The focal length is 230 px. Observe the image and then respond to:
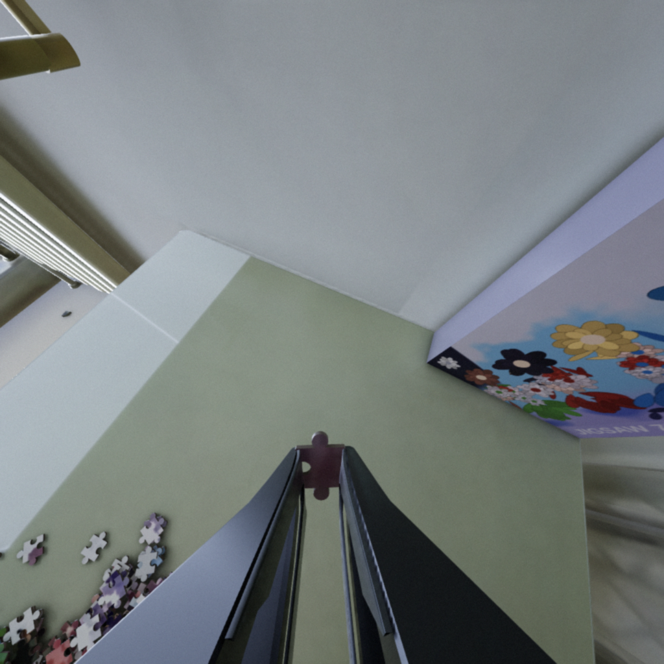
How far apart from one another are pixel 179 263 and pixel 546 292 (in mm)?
534

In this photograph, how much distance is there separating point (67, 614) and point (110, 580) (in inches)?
1.87

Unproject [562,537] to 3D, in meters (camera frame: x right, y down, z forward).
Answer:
(0.302, 0.269, 0.297)

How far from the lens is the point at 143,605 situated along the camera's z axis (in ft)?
0.103

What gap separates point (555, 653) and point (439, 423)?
251 mm

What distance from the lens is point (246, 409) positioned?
0.327 m

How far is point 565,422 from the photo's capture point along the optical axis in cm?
33.8

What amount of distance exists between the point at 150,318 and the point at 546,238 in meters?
0.531

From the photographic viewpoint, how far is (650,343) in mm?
195

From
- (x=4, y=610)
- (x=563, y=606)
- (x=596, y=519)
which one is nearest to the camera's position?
(x=4, y=610)

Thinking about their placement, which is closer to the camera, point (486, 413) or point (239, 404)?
point (239, 404)

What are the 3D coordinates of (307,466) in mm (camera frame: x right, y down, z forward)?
(-33, 181, 304)

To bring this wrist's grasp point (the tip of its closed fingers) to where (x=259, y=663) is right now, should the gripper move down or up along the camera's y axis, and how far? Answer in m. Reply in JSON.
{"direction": "down", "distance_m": 0.024}

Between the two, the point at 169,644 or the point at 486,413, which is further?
the point at 486,413

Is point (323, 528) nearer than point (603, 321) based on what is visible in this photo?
No

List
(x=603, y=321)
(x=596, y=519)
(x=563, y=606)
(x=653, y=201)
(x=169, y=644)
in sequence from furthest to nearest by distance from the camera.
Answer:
(x=596, y=519), (x=563, y=606), (x=603, y=321), (x=653, y=201), (x=169, y=644)

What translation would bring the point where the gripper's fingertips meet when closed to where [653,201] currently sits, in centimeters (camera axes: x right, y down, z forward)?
(19.5, -12.7, 4.7)

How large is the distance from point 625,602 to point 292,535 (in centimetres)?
73.3

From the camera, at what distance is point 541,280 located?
198mm

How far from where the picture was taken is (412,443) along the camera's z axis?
32.9 centimetres

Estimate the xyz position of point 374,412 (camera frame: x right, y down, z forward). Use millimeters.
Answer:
(64, 121, 342)

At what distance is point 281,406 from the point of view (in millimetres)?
333

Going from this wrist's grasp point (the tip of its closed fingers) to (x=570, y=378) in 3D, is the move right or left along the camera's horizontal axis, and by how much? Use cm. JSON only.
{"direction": "right", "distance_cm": 28.5}

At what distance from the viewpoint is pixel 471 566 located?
0.275 meters

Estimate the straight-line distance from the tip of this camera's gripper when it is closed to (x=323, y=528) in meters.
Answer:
0.269

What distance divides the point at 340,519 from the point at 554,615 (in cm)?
41.8

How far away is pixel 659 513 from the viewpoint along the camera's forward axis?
418 millimetres
